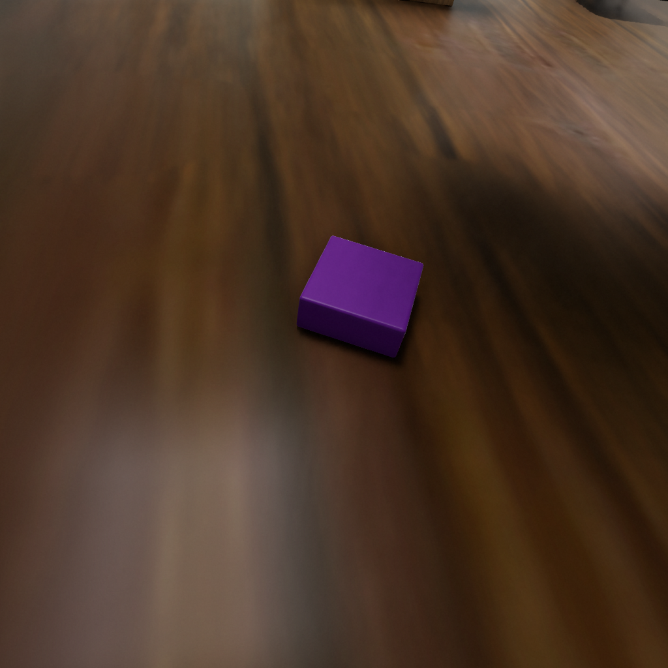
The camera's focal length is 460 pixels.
- camera to the point at 263,210 longer than camera to the purple square block at pixel 334,304?
- Yep.
- camera to the point at 67,525 distance pls
I need it in centimeters. Round it.
- Approx. 8 cm.
- Guess how far the point at 166,616 is from the lens. I need it in centimeters. Round it.
- Approx. 8 cm.
- From where this photo was taken, how far away is the point at 36,582 in centimeters? Round it.
- Approx. 8 cm.
- how far away is the point at 223,603 from the camera in this shot
I need it in centimeters. Round it.
- Approx. 8 cm.
